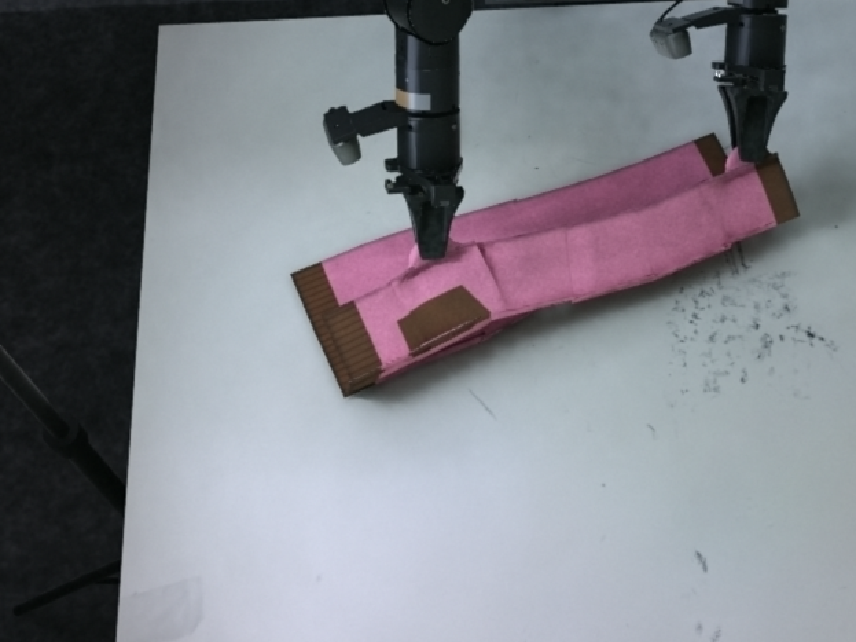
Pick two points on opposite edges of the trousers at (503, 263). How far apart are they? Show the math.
Actual size ≈ 47.2 cm
Endpoints: (315, 335), (778, 159)
Size in pixels = √((778 − 315)² + (335 − 159)²) = 495 px
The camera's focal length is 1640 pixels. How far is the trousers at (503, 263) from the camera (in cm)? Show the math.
Depth = focal length × actual size / size in pixels = 1640 × 47.2 / 495 = 156.4 cm
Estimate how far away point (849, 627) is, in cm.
147.2
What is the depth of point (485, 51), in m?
1.741
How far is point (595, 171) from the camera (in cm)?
167.6
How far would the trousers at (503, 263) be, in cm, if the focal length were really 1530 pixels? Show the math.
Depth = focal length × actual size / size in pixels = 1530 × 47.2 / 495 = 145.9 cm
